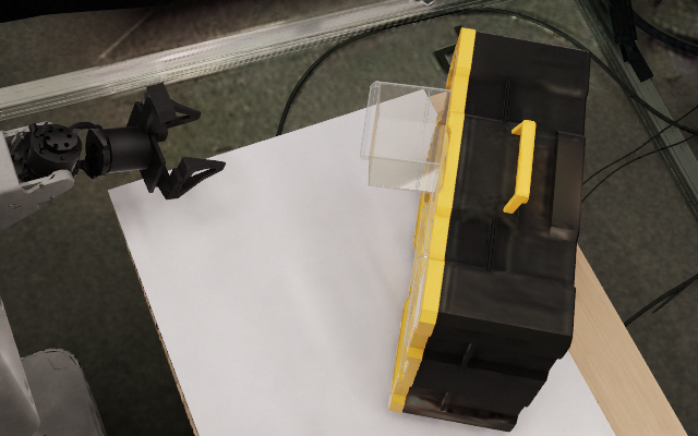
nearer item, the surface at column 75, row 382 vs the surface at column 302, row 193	surface at column 302, row 193
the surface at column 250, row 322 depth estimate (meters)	1.38
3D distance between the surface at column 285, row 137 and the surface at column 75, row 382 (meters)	0.58
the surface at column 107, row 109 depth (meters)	2.30
